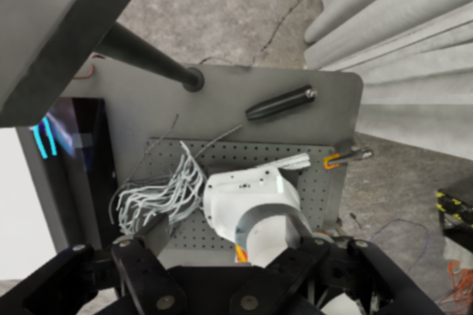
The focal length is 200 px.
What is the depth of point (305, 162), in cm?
46.8
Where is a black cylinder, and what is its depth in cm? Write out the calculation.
Location: (272, 108)
Edges: (246, 115), (316, 91)
Size in pixels = √((316 - 246)² + (115 - 91)²) = 74 px
Real size ≈ 15.0 cm
Depth = focal length × real size / size in pixels = 200 × 15.0 / 74 = 40.5 cm
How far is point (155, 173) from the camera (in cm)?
49.6
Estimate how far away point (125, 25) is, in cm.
118.4
